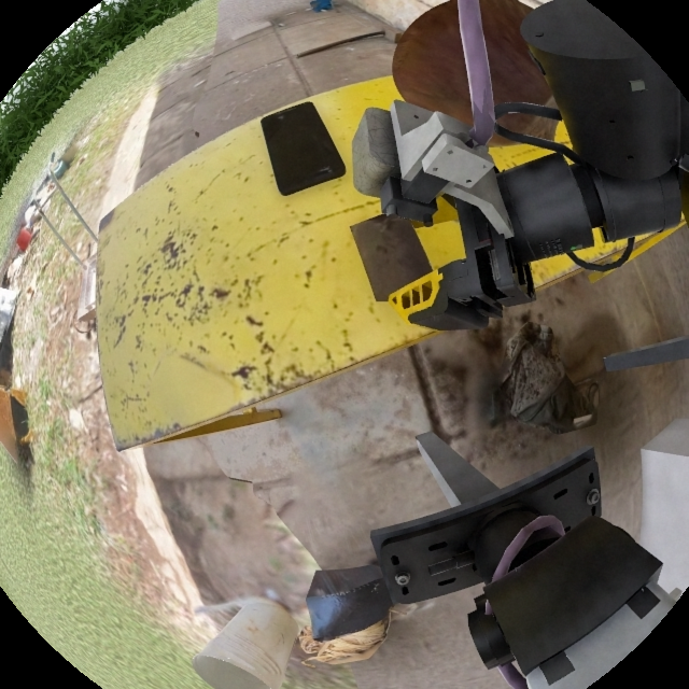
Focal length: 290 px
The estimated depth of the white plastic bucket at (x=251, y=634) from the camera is 63.6 cm.
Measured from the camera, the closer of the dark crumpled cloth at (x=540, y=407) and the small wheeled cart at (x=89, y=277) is the dark crumpled cloth.
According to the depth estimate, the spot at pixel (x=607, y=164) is 6.3 cm from the camera.
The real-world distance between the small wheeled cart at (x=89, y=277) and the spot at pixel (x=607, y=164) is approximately 200.6 cm.
